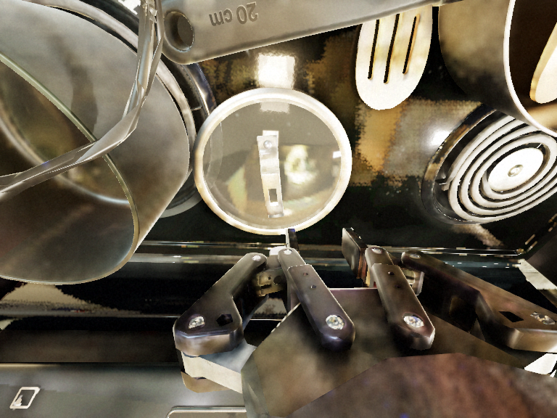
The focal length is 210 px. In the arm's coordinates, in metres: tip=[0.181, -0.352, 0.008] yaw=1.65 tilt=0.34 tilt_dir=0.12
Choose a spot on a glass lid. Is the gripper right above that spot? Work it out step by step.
Glass lid: pixel (297, 157)
Going straight down, the gripper lands at: (305, 188)
Offset right in the image ≈ -0.010 m
Offset up in the image ≈ 0.038 m
Image right, in the arm's axes = (cos(yaw), sin(yaw)) = (cos(1.65), sin(1.65)) = (-0.079, 0.997)
Image up, in the arm's axes = (-sin(yaw), cos(yaw)) = (-0.997, -0.079)
Move = offset right × image right + offset up × image up = -0.010 × (-0.079, 0.997) + 0.038 × (-0.997, -0.079) = (-0.037, -0.013) m
Goal = tip + move = (0.181, -0.352) + (-0.037, -0.013) = (0.144, -0.365) m
Length of the move = √((-0.037)² + (-0.013)²) = 0.039 m
Lined up (within 0.02 m)? 0.039 ≥ 0.02, so no
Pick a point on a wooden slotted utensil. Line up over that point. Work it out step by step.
Wooden slotted utensil: pixel (388, 95)
Going straight down, the gripper lands at: (305, 188)
Offset right in the image ≈ 0.072 m
Offset up in the image ≈ 0.091 m
Image right, in the arm's axes = (cos(yaw), sin(yaw)) = (cos(1.65), sin(1.65)) = (-0.079, 0.997)
Image up, in the arm's axes = (-sin(yaw), cos(yaw)) = (-0.997, -0.079)
Move = offset right × image right + offset up × image up = 0.072 × (-0.079, 0.997) + 0.091 × (-0.997, -0.079) = (-0.096, 0.065) m
Goal = tip + move = (0.181, -0.352) + (-0.096, 0.065) = (0.085, -0.287) m
Length of the move = √((-0.096)² + 0.065²) = 0.116 m
Lined up before the move (within 0.02 m)? 0.116 ≥ 0.02, so no
